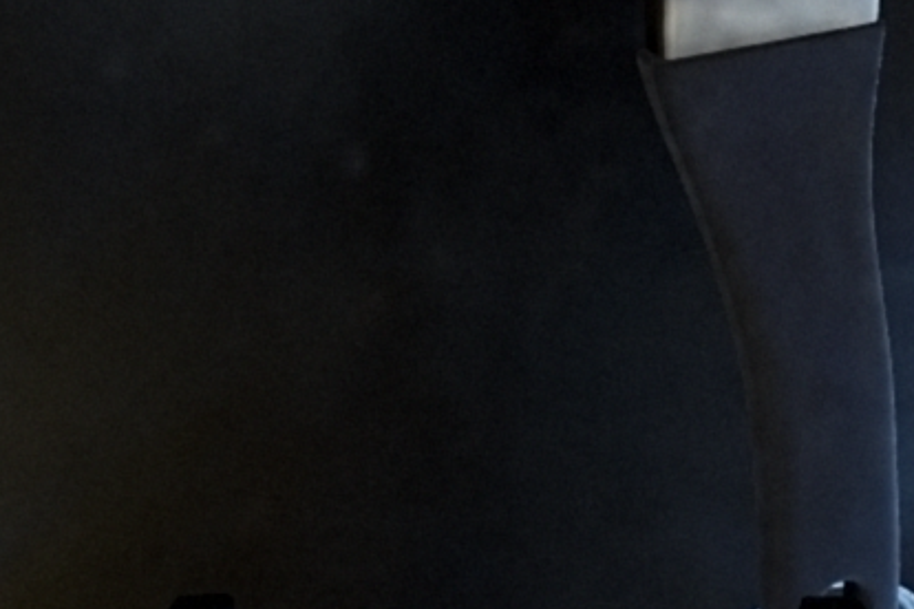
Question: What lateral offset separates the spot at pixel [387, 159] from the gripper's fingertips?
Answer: Left by 0.029 m.

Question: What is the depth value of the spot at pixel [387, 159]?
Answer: 0.199 m.

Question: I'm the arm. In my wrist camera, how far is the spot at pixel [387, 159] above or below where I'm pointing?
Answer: Up by 0.056 m.

